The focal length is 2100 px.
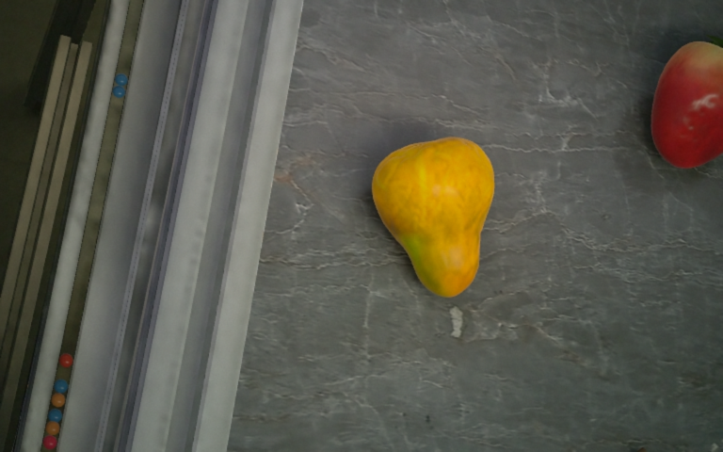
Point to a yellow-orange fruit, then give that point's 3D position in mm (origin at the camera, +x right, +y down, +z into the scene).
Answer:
[434,223], at (39, -1, 1118)

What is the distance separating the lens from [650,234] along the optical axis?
1.210 metres

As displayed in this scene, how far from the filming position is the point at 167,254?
0.678 m

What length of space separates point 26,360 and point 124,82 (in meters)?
0.722

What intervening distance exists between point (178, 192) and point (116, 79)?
1.716 feet

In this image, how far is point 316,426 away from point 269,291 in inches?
3.06

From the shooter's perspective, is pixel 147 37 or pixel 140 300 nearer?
pixel 140 300

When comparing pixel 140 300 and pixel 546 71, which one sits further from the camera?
pixel 546 71

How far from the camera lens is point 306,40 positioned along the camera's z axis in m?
1.194

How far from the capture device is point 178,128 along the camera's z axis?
115.9 centimetres

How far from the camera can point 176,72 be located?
1.174 m

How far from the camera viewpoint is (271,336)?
3.650 feet

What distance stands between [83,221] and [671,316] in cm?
33.5

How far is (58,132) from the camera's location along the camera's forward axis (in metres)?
1.808

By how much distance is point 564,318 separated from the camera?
1170 mm

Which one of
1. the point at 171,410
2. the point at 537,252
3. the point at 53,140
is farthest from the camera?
the point at 53,140

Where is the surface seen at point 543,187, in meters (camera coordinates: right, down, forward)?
(0.104, -0.022, 1.201)

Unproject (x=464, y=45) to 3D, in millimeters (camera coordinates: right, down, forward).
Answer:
(60, -105, 1226)
